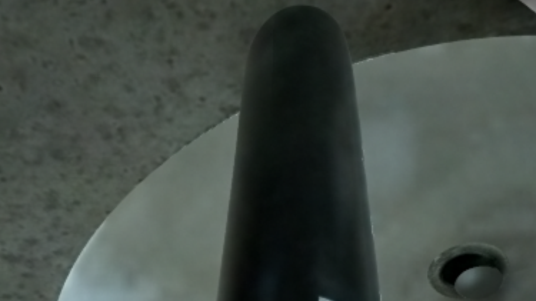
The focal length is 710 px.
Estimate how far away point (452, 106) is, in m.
0.429
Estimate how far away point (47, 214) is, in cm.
31.9
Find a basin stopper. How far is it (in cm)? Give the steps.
Pixel: (476, 278)
Opposite edges: (455, 281), (503, 281)
Size in the image = 503 - 455 = 48 px
Physical size ~ 3.6 cm
Distance = focal length * physical size / size in the image = 710 * 3.6 / 48 = 53.2 cm
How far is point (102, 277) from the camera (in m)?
0.446
